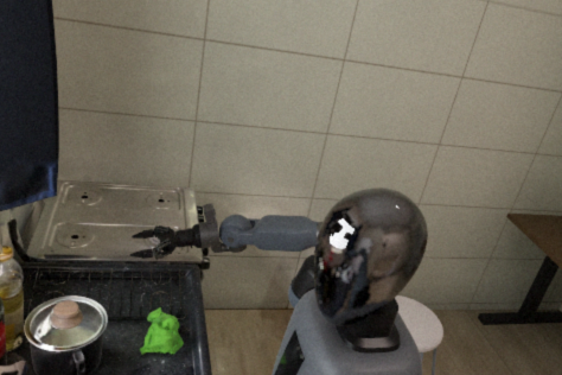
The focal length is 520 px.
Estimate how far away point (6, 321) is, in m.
1.197
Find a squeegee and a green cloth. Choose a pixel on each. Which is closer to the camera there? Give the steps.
Squeegee: pixel (0, 369), depth ≈ 112.9 cm
Green cloth: pixel (164, 331), depth ≈ 133.8 cm
Comparison: 112.9 < 133.8
Closer: squeegee
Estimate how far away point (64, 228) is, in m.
1.708
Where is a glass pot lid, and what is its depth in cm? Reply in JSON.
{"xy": [89, 318], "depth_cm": 121.6}
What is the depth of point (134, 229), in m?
1.782
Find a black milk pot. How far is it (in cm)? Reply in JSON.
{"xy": [61, 362], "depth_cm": 116.3}
